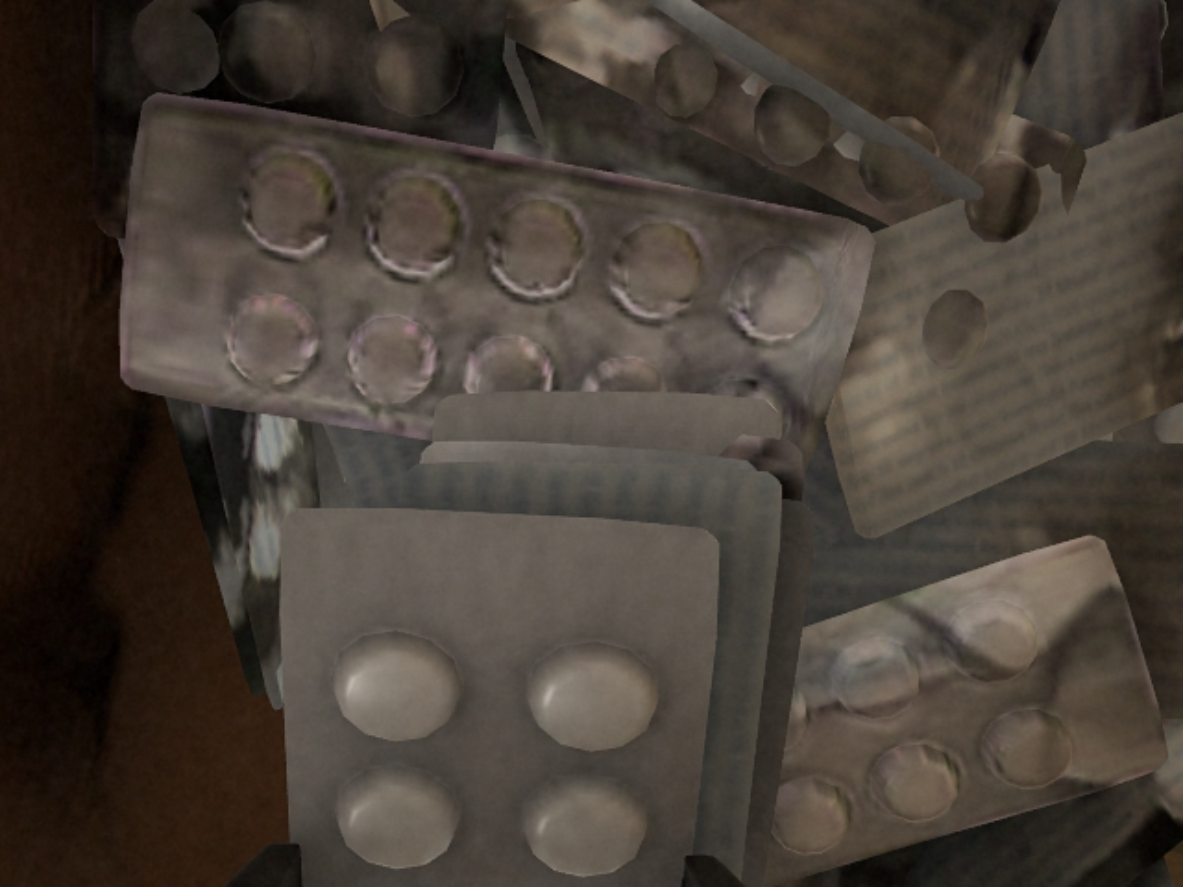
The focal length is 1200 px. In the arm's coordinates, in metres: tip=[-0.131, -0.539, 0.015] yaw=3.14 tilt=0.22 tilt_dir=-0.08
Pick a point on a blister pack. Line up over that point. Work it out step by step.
Blister pack: at (963, 695)
Going straight down, the gripper lands at: (517, 818)
Offset right in the image ≈ 0.047 m
Offset up in the image ≈ 0.003 m
Image right, in the arm's axes = (cos(yaw), sin(yaw)) = (cos(3.14), sin(3.14)) = (-1.000, 0.002)
Image up, in the arm's axes = (-sin(yaw), cos(yaw)) = (-0.002, -1.000)
Move = offset right × image right + offset up × image up = 0.047 × (-1.000, 0.002) + 0.003 × (-0.002, -1.000) = (-0.047, -0.003) m
Goal = tip + move = (-0.131, -0.539) + (-0.047, -0.003) = (-0.178, -0.542) m
Length of the move = √((-0.047)² + (-0.003)²) = 0.047 m
Already lined up (within 0.02 m)? 0.047 ≥ 0.02, so no
